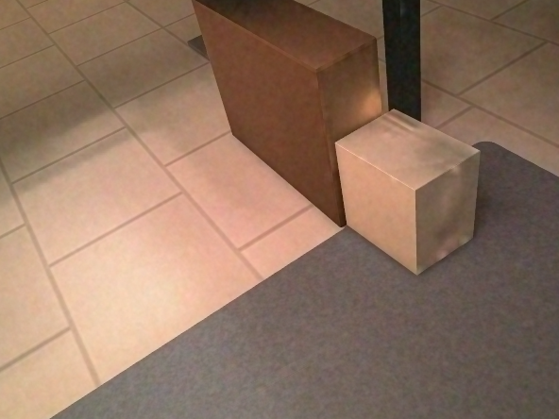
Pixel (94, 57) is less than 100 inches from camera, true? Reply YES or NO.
YES
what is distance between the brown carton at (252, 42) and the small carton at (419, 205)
15.4 inches
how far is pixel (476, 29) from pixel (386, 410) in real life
42.4 inches
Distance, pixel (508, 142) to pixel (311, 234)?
17.7 inches
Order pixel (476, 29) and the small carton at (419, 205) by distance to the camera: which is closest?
The small carton at (419, 205)
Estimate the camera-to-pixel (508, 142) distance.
43.0 inches
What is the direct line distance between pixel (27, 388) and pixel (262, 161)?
24.6 inches
